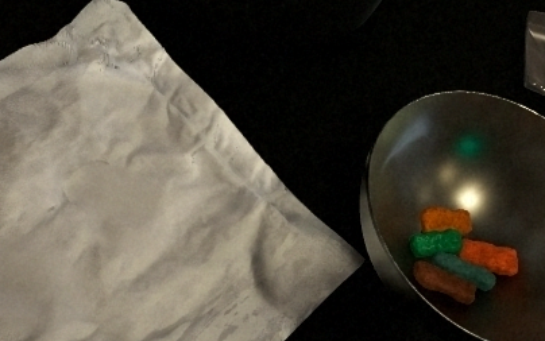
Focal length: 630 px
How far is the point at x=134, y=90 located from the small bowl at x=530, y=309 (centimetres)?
The small bowl at x=530, y=309 lies at a distance from the point at x=134, y=90 of about 21.9 centimetres.
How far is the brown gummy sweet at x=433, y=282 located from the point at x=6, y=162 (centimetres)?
The point at x=6, y=162 lies at a distance from the brown gummy sweet at x=433, y=282 of about 20.0 centimetres.
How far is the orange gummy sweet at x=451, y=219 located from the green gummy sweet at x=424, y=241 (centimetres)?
The green gummy sweet at x=424, y=241 lies at a distance from the orange gummy sweet at x=451, y=219 of about 2.0 centimetres.
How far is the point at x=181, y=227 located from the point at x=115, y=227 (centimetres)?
The point at x=115, y=227 lies at a distance from the point at x=181, y=227 of about 2.9 centimetres.
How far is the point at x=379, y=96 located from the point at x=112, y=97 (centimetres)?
The point at x=112, y=97 lies at a distance from the point at x=379, y=96 of about 15.0 centimetres.
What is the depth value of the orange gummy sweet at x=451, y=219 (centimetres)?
The orange gummy sweet at x=451, y=219 sits 31.4 centimetres from the camera.
